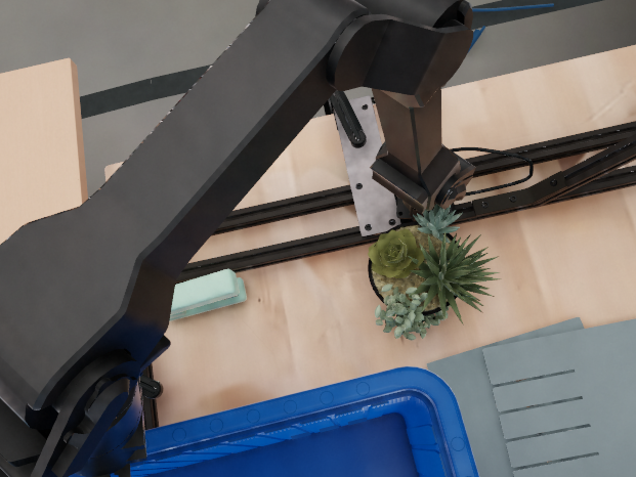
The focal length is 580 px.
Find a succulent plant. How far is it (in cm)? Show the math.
Location: (417, 250)
Edge pixels: (406, 222), (447, 312)
Span in pixels = √((447 − 406)² + (312 − 222)²) = 99 px
Actual span ≈ 11.3 cm
Depth = focal length × actual span ÷ span in pixels = 580 × 11.3 ÷ 99 = 66.2 cm
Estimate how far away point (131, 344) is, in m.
0.250
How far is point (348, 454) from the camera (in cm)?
65.2
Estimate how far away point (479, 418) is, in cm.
65.8
